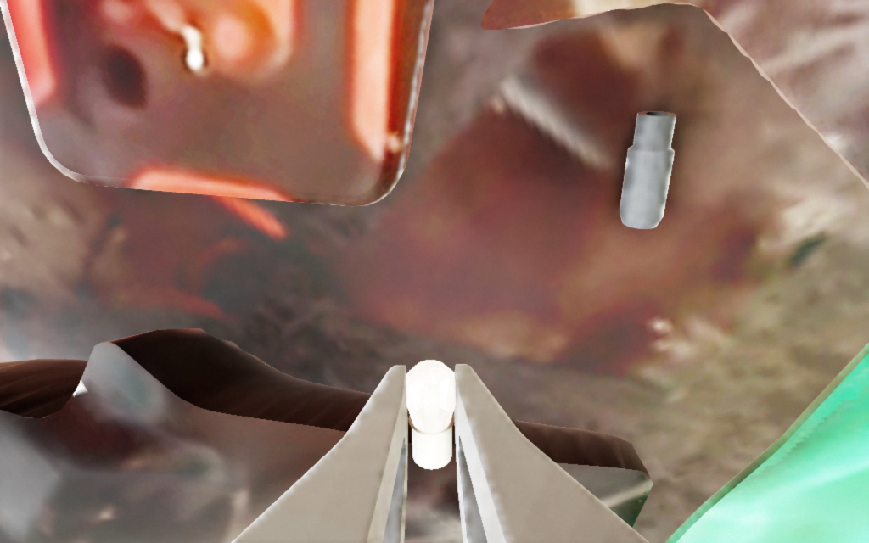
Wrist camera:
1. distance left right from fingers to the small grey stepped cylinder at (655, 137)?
right: 6.2 centimeters
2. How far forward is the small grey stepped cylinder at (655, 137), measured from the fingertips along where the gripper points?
roughly 5.4 centimeters
